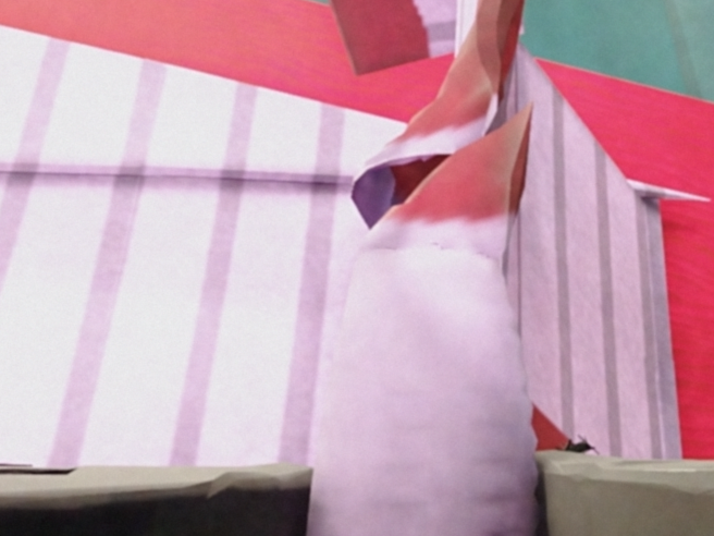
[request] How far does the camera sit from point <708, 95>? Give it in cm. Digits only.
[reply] 58.4
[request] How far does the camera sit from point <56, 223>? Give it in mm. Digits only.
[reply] 340
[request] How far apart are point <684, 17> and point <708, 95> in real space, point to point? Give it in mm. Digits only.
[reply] 50
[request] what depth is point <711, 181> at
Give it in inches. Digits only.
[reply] 16.7
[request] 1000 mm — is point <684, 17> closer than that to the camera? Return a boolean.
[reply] True
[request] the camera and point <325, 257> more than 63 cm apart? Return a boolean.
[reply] False
